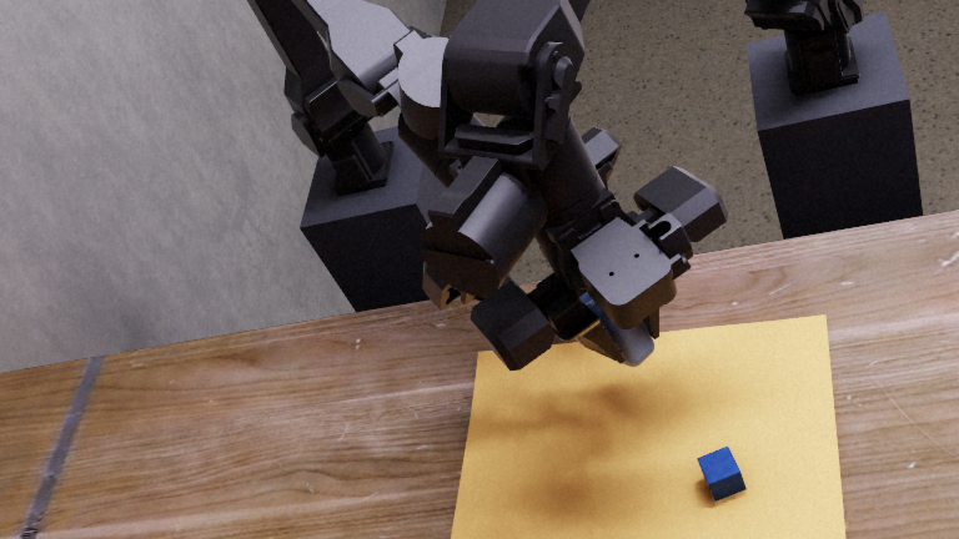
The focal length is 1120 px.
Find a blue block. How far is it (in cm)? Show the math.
Location: (719, 475)
Edges: (713, 451), (730, 495)
Size in pixels = √((730 - 713)² + (495 - 451)²) = 47 px
Physical size ≈ 3.4 cm
Distance from the camera = focal length × physical size / size in pixels = 1120 × 3.4 / 47 = 81.0 cm
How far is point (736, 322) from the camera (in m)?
0.941
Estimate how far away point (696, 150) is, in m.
2.388
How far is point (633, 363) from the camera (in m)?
0.827
